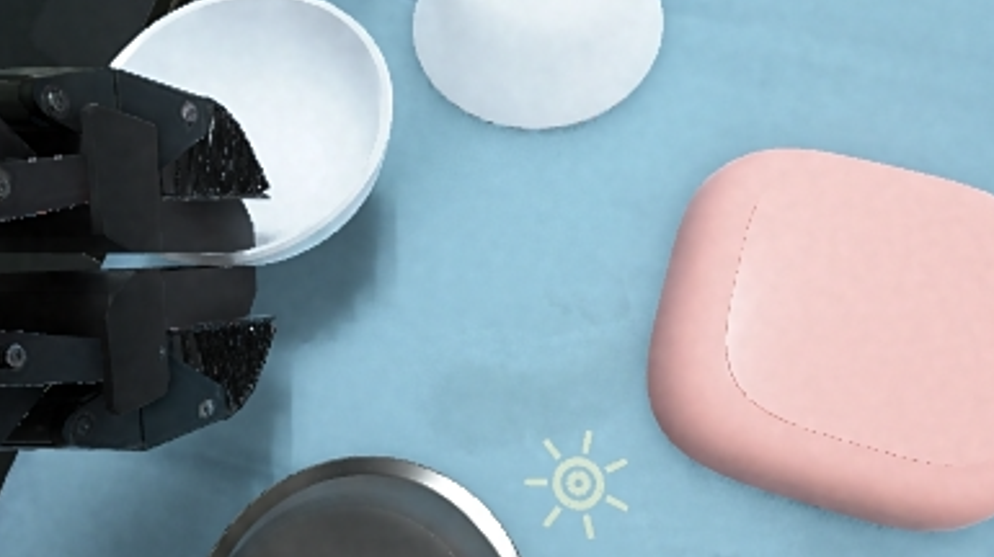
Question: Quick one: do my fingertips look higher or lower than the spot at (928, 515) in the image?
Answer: higher

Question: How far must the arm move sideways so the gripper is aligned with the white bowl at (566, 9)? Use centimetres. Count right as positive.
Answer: +10.6

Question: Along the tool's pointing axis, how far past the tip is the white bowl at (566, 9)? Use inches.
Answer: 2.1

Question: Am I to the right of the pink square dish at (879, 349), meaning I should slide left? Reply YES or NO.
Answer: NO

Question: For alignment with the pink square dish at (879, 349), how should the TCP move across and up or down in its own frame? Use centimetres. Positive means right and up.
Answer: [+20.5, -2.9]

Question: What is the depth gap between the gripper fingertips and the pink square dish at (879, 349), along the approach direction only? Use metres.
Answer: 0.009

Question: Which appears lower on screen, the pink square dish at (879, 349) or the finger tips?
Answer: the pink square dish at (879, 349)

